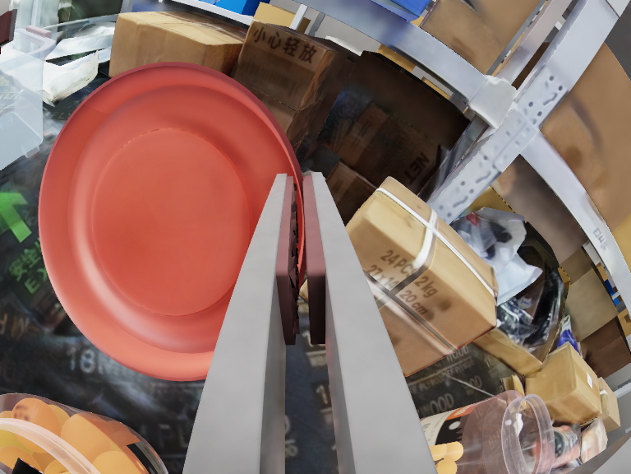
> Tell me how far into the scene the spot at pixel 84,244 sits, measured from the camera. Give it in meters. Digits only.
0.104
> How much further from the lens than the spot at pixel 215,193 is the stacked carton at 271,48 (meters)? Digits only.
0.242
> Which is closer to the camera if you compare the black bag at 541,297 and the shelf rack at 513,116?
shelf rack
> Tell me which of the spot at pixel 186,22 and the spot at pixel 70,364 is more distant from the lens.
spot at pixel 186,22
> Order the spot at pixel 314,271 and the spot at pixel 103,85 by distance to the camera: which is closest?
spot at pixel 314,271
